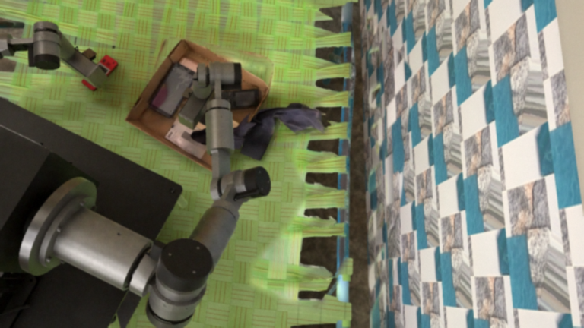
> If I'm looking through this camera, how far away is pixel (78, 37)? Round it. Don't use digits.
One hundred forty-eight centimetres
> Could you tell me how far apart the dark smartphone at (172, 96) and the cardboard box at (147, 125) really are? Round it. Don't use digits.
Eleven centimetres
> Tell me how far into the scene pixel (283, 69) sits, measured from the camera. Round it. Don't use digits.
One hundred fifty-one centimetres
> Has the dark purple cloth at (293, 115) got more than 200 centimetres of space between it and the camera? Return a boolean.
False
